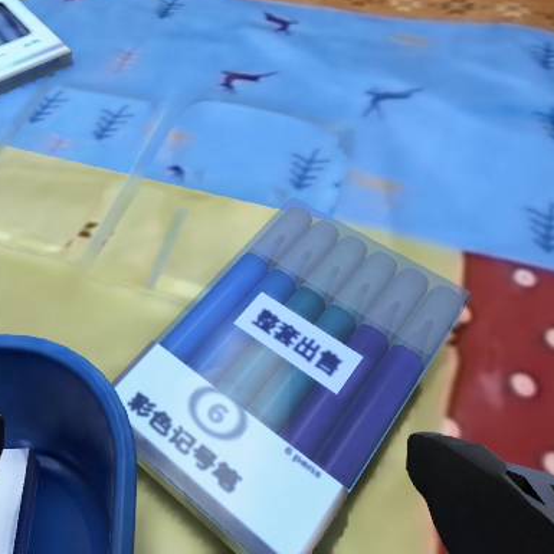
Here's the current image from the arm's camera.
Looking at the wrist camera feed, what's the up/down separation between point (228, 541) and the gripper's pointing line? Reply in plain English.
Target offset 73 millimetres down.

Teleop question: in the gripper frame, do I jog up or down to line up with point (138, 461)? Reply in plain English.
Move down.

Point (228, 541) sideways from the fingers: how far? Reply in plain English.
Something like 10 millimetres to the right.

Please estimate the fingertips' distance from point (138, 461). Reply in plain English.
Distance is 122 millimetres.

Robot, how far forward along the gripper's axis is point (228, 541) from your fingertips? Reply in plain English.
Something like 84 millimetres.

